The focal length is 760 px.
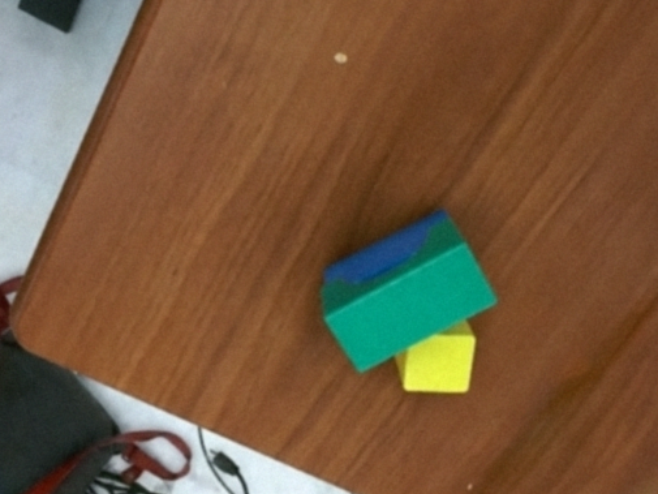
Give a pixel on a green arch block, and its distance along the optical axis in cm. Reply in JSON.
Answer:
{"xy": [420, 295], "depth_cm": 28.7}

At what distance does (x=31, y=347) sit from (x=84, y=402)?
88.0 centimetres

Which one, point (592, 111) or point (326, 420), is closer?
point (592, 111)

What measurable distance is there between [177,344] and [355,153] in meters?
0.122

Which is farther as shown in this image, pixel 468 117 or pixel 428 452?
pixel 428 452

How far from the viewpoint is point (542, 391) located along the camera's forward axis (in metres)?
0.376

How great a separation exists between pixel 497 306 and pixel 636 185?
3.07 inches

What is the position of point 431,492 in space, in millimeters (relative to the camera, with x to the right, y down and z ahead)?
(53, 129, 395)

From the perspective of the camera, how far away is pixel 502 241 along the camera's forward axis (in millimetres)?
346

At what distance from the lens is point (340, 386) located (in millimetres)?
368

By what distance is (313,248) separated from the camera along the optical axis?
341mm

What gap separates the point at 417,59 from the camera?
31.4cm

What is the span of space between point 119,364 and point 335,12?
18.7cm

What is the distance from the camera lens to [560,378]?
37.4 cm

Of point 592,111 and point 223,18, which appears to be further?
point 592,111

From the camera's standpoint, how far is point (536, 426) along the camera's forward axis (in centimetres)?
38.4

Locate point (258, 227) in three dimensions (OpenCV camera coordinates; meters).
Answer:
(-0.032, -0.008, 0.336)

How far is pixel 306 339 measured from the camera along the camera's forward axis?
358mm
